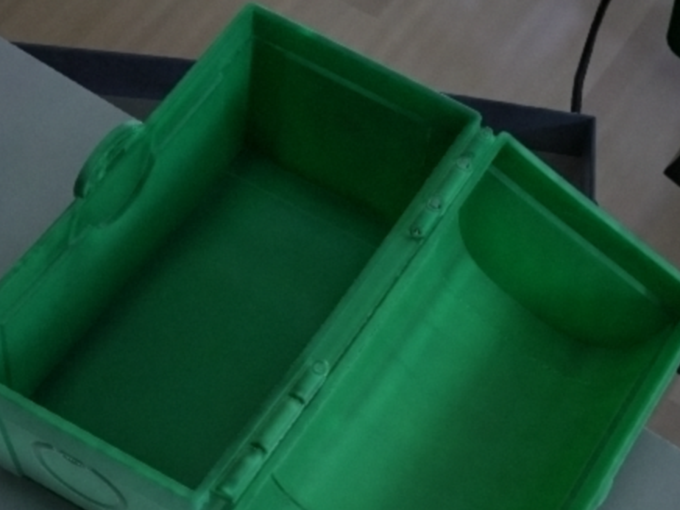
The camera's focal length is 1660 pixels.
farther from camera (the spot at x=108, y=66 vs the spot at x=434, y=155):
The spot at x=108, y=66
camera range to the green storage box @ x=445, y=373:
45.5 cm
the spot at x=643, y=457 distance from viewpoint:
45.7 cm
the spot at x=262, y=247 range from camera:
49.0 cm
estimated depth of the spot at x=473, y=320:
46.5 cm
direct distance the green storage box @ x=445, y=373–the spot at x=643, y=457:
6.0 cm
